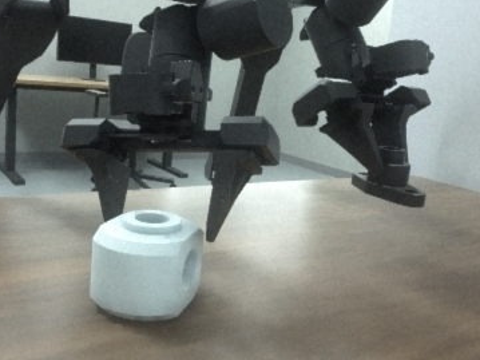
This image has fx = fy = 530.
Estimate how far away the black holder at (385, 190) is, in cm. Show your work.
True size ≈ 5.7 cm
Edges: (385, 199), (401, 148)
Size in pixels = √((401 - 385)² + (199 - 148)²) = 53 px
Depth = focal length × true size / size in pixels = 530 × 5.7 / 53 = 57.0 cm
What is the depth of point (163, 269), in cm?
39.0
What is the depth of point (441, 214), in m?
0.83
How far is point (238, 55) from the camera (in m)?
0.45
